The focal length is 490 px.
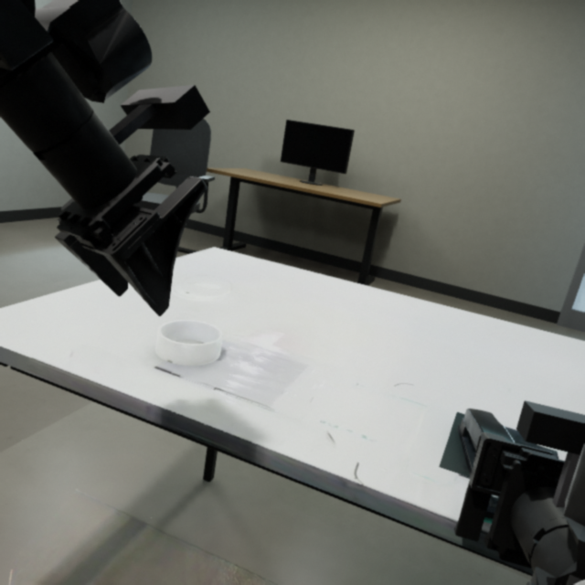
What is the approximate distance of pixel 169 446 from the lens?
66.38 inches

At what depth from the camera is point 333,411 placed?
647 millimetres

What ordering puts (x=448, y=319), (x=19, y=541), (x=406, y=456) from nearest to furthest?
(x=406, y=456), (x=448, y=319), (x=19, y=541)

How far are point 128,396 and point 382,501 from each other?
0.329 m

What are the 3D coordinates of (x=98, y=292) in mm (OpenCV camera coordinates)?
(-369, 1, 921)

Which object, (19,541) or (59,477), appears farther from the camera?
(59,477)

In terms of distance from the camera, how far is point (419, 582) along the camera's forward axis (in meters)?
1.310

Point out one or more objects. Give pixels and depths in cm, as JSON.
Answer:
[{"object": "white tape roll", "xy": [174, 356], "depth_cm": 70.1}]

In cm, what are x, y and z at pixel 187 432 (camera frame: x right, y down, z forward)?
(-12.7, 17.0, 58.7)

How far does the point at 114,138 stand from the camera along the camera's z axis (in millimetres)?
396

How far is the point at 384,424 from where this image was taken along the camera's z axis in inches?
25.07

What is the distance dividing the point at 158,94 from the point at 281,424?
0.393 m

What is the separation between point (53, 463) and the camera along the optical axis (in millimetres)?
1517

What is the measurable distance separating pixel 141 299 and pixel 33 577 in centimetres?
77.2

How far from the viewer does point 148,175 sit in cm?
39.5

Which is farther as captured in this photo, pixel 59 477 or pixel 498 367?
pixel 59 477

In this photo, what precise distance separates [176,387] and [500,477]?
1.317ft

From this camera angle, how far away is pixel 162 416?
0.596 meters
